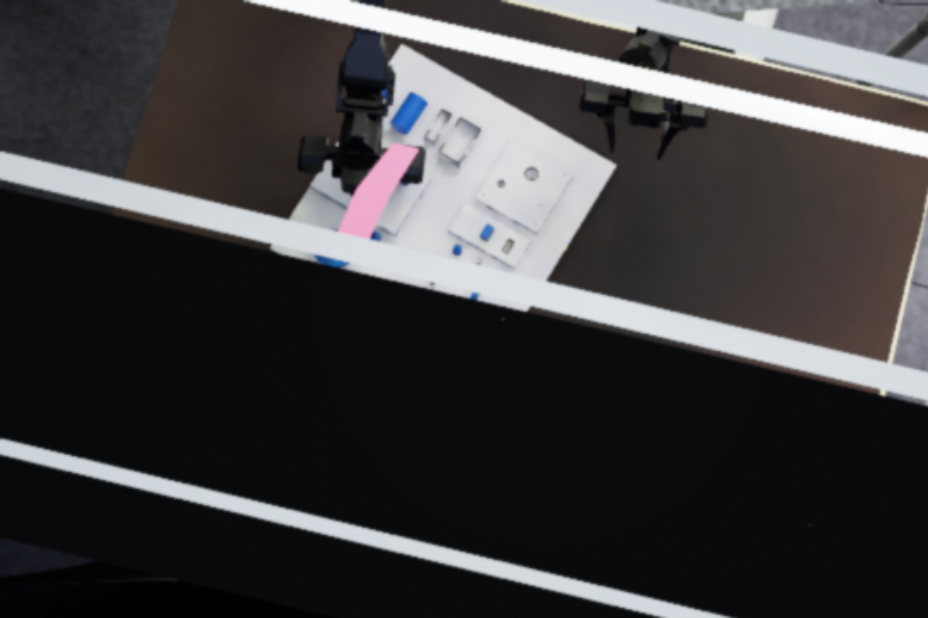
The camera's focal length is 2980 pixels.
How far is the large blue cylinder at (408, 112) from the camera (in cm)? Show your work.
True span ≈ 6.4 cm
Edge pixels: (397, 130), (420, 95)
Span in pixels = √((420 − 397)² + (130 − 95)²) = 42 px
Depth = focal length × true span / span in pixels = 2980 × 6.4 / 42 = 454.1 cm
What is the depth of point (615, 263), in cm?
451.2
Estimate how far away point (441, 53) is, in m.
4.591
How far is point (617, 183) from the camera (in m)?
4.546
